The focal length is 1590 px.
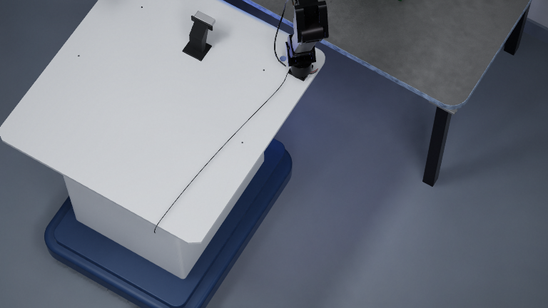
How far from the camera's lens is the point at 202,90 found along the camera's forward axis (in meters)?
4.561

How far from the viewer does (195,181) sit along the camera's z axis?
443.0 centimetres

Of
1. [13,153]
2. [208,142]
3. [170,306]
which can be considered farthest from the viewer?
[13,153]

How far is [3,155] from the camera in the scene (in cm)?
531.8

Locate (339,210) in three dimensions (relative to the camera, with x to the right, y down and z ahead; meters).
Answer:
(0.215, 0.187, 5.224)

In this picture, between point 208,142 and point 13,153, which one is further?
point 13,153

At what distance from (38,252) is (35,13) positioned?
35.52 inches

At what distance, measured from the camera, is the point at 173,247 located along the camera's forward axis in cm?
473.2

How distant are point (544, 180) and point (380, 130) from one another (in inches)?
22.48

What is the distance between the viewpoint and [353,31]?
4.652 meters

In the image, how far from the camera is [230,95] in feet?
14.938

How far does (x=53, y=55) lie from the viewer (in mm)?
5480

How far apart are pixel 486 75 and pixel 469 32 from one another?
809mm

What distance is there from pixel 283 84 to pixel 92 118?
0.557 meters

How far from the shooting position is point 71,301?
5093 mm

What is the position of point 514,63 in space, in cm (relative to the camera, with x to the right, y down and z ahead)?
(82.6, -31.1, 545.6)

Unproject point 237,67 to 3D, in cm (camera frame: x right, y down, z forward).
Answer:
(-10.7, -25.1, 459.6)

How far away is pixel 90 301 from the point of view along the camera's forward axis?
5.092m

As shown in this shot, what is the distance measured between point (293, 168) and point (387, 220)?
1.181 ft

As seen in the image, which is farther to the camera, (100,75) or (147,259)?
(147,259)

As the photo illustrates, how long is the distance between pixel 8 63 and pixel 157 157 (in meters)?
1.208

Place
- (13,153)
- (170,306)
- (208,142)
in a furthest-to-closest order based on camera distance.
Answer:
(13,153) → (170,306) → (208,142)

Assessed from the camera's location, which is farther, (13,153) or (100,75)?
(13,153)
